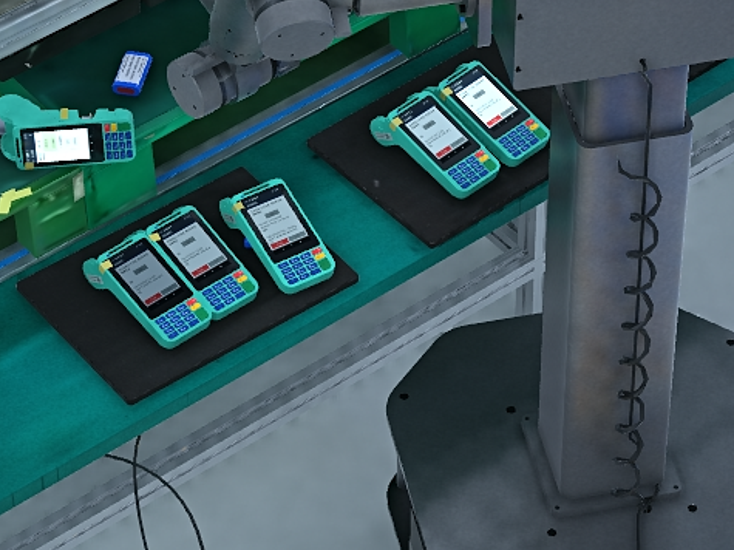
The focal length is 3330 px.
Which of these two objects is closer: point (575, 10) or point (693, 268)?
point (575, 10)

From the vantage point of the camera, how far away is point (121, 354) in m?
4.081

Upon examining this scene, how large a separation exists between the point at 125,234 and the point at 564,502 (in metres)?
0.664

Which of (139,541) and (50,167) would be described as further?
(139,541)

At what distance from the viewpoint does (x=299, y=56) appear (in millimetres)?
3680

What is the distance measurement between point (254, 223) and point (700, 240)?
1252 mm

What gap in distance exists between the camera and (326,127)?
438.2cm

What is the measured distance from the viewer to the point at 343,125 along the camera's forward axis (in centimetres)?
436.7

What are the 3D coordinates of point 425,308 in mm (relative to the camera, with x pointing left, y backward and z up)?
(-86, -4887, -49)

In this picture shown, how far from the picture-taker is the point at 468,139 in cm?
429.7

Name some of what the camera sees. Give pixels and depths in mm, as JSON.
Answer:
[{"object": "teal payment terminal", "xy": [442, 153], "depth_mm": 4278}]

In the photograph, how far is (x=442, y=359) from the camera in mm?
4501

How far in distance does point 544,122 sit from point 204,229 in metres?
0.501

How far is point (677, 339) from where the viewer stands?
4523mm

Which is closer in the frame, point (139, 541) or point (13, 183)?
point (13, 183)

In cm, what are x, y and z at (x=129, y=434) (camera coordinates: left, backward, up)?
(28.7, -402.5, -19.3)

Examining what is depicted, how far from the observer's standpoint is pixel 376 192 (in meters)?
4.279

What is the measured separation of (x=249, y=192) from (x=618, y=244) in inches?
19.77
